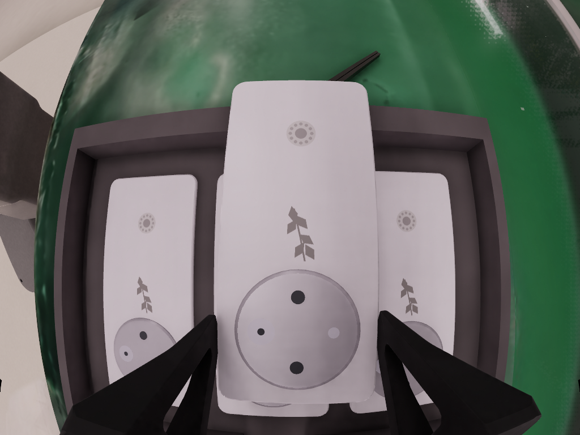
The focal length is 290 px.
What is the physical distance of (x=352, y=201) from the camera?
128 mm

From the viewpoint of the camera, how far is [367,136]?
134 millimetres

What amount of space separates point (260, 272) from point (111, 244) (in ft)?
0.411

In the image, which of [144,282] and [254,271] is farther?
[144,282]

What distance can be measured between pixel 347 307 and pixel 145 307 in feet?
0.434

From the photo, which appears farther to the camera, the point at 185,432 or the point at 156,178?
the point at 156,178

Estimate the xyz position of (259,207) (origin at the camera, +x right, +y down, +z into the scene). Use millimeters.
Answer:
(-14, -5, 128)

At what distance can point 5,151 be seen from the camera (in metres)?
0.268

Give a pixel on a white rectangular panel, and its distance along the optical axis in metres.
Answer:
(318, 309), 0.117 metres

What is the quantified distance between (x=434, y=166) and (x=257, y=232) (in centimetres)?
13.7

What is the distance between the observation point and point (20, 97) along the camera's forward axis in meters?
0.283

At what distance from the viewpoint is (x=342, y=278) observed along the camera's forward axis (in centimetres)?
12.1

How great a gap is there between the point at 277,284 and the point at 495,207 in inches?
5.77

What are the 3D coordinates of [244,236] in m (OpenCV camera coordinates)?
(-0.020, 0.008, 0.126)

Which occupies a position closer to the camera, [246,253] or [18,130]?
[246,253]

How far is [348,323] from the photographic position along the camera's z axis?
11.6 centimetres

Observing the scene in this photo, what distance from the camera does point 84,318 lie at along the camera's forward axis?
17.0 centimetres

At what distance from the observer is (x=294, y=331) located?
0.380 feet
